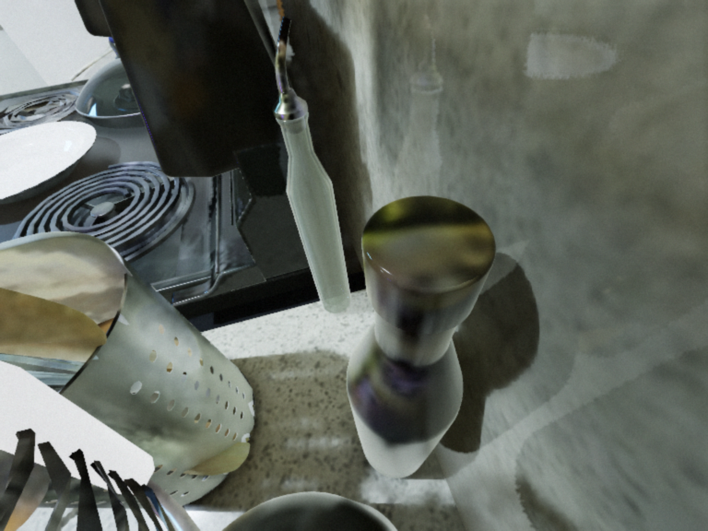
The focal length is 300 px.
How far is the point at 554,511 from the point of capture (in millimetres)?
98

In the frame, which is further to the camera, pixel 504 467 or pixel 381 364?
pixel 504 467

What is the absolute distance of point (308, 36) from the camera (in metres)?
0.313

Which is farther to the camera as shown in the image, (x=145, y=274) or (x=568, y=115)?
(x=145, y=274)

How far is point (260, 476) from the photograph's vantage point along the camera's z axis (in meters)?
0.248

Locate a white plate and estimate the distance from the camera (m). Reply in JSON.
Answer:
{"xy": [34, 168], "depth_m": 0.493}

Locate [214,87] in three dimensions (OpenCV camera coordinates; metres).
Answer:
(-0.083, -0.105, 0.179)

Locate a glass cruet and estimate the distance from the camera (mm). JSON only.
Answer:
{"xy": [304, 174], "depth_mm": 202}

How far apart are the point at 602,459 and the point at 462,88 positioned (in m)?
0.102

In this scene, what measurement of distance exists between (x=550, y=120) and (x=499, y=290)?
0.051m

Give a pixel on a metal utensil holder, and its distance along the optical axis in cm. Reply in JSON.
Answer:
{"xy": [134, 340], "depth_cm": 14.3}

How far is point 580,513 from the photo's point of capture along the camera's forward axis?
0.281 feet

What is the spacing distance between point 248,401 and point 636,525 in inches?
10.34

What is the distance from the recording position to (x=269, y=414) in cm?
27.8

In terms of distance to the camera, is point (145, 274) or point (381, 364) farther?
point (145, 274)

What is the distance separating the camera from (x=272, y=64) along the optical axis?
0.180 metres

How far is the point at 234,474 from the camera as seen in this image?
0.251m

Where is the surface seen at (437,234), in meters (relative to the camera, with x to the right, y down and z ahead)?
(0.019, -0.007, 0.068)

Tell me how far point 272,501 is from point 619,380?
0.356 ft

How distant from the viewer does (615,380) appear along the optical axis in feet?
0.206
